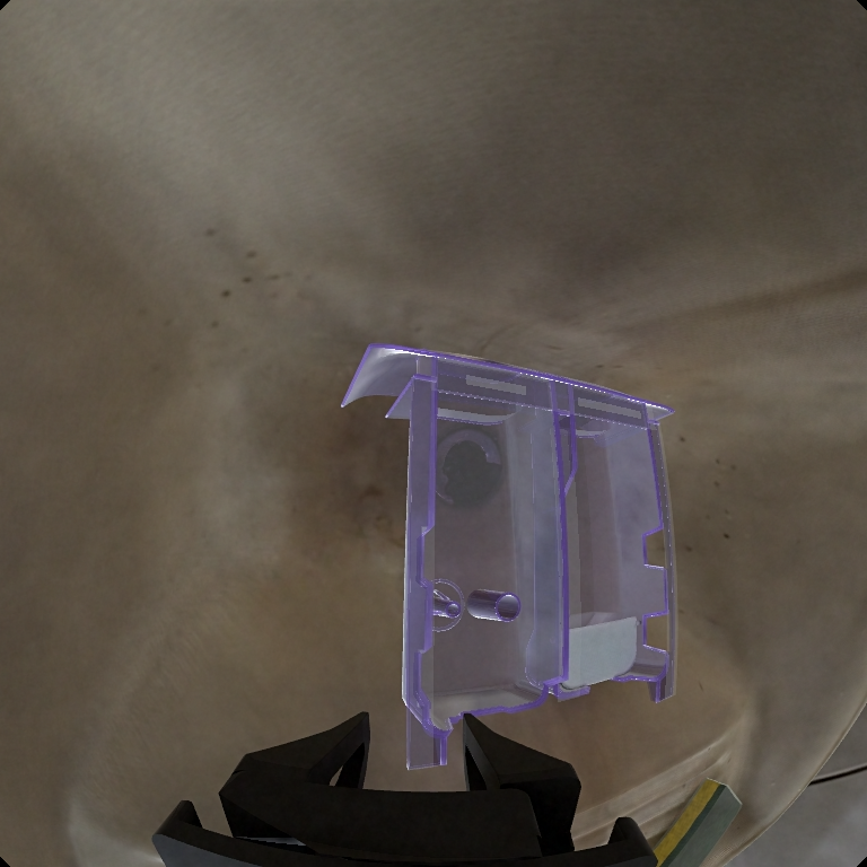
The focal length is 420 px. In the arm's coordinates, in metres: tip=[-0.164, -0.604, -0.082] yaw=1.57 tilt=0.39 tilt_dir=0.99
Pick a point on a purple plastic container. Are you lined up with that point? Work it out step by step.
Purple plastic container: pixel (495, 550)
Spot straight below the gripper: (409, 710)
Error right in the image ≈ 0.078 m
Error up in the image ≈ 0.032 m
Image right, in the arm's axes = (cos(yaw), sin(yaw)) = (cos(1.57), sin(1.57)) = (0.001, 1.000)
Image up, in the arm's axes = (-sin(yaw), cos(yaw)) = (-1.000, 0.001)
Move = error right × image right + error up × image up = 0.078 × (0.001, 1.000) + 0.032 × (-1.000, 0.001) = (-0.032, 0.078) m
Target = tip + move = (-0.164, -0.604) + (-0.032, 0.078) = (-0.196, -0.526) m
Length of the move = √((-0.032)² + 0.078²) = 0.084 m
Lined up (within 0.02 m)? 0.084 ≥ 0.02, so no
